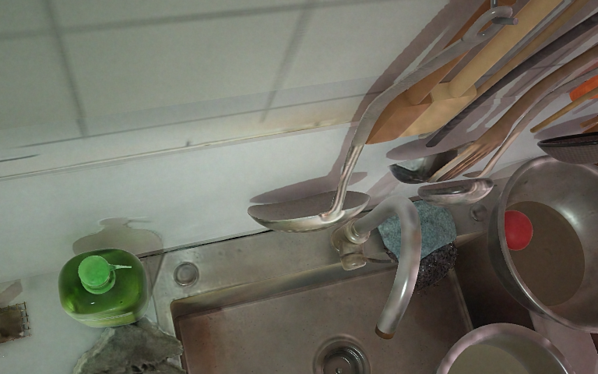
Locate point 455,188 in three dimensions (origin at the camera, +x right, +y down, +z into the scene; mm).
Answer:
(181, 1, 663)

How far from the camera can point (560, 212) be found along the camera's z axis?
108.5 cm

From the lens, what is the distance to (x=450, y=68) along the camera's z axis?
0.45 metres

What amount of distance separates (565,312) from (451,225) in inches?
9.97

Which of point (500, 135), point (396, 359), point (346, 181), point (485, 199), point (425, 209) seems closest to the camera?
point (500, 135)

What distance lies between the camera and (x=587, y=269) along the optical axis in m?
1.06

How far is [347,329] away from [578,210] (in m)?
0.49

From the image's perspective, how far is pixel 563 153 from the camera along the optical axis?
77.3cm

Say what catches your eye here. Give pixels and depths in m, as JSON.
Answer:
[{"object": "hanging black utensil", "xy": [580, 26], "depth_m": 0.429}, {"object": "long thin brown stick", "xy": [588, 94], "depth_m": 0.605}, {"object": "silver tap", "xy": [391, 316], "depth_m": 0.667}, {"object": "green soap bottle", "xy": [99, 276], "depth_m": 0.598}, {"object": "hanging wooden spatula", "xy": [521, 104], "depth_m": 0.517}, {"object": "hanging steel soup ladle", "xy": [444, 194], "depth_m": 0.667}]

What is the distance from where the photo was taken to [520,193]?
1.06m

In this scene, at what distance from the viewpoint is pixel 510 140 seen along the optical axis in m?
0.60

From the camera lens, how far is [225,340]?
3.519 ft

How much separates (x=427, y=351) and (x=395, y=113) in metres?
0.78

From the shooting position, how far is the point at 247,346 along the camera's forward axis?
107.9 centimetres

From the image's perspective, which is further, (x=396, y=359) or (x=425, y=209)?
(x=396, y=359)

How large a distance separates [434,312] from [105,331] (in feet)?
2.16

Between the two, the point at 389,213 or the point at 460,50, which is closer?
the point at 460,50

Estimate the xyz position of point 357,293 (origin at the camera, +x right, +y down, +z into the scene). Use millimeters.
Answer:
(117, 215, 1158)
